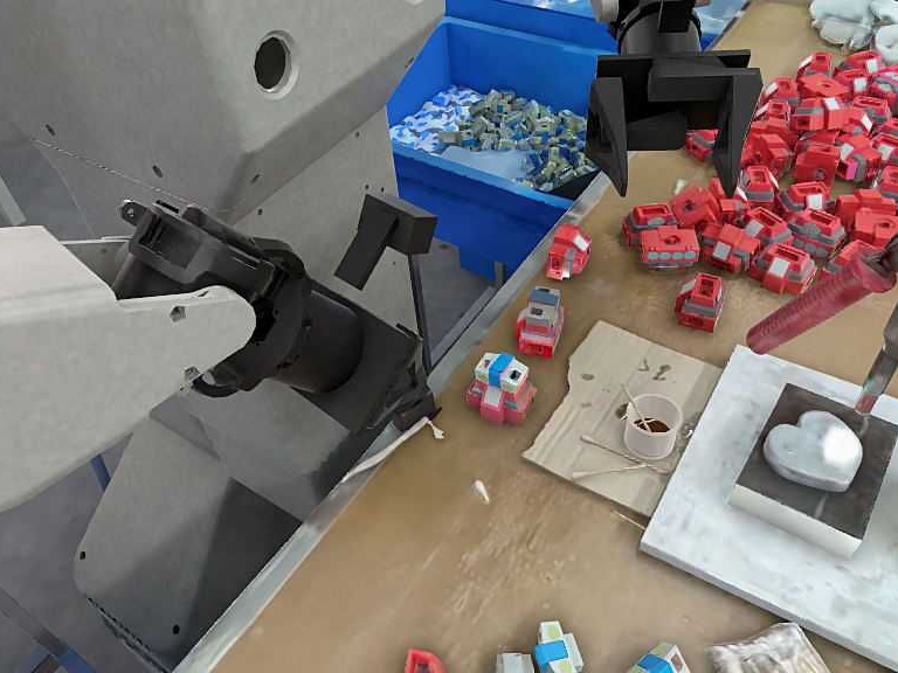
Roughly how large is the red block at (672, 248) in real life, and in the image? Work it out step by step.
True size ~ 5.2 cm
Opposite edges: (639, 248), (698, 248)
Size in the image = 698 - 639 = 59 px
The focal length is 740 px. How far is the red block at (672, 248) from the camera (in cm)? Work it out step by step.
Depth = focal length * true size / size in the image = 740 * 5.2 / 59 = 65.2 cm
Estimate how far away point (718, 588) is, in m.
0.48
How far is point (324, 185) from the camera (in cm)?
51.9
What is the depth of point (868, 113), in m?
0.80
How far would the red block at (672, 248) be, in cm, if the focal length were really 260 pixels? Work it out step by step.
Depth = focal length * true size / size in the image = 260 * 5.2 / 59 = 22.9 cm
